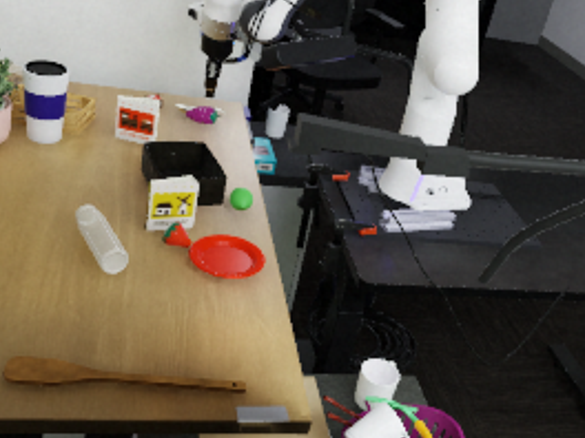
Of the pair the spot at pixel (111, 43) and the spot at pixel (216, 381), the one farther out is the spot at pixel (111, 43).
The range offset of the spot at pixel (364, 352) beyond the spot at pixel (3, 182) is 3 ft.
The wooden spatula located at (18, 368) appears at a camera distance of 3 ft.
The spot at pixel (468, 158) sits 4 ft from the camera.
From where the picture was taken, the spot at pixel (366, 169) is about 6 ft away.
